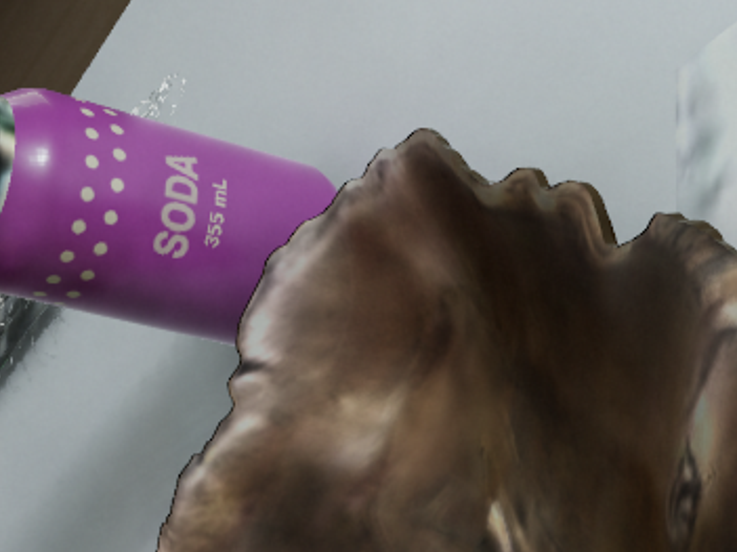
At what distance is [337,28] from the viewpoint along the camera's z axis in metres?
0.77

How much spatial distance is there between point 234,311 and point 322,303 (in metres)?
0.06

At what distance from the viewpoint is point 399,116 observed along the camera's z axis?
2.358ft

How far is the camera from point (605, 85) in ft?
2.03

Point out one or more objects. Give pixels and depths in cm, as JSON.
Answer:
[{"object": "purple soda can", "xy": [68, 200], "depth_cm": 67.4}, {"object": "brown wooden dish", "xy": [494, 534], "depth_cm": 59.6}]

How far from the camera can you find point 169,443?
2.681 feet

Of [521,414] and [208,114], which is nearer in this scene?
[521,414]

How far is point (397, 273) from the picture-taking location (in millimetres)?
646

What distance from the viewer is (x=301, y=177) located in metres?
0.72

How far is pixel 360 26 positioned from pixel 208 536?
19.5 cm

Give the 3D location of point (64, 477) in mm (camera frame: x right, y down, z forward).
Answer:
(-124, 82, 897)

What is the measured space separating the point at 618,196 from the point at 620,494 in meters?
0.10

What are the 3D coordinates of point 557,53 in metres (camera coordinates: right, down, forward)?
(0.056, -0.066, 0.644)

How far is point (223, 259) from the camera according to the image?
27.57 inches

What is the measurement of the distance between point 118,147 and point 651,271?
24.1 centimetres

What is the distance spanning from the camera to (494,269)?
59.5 cm
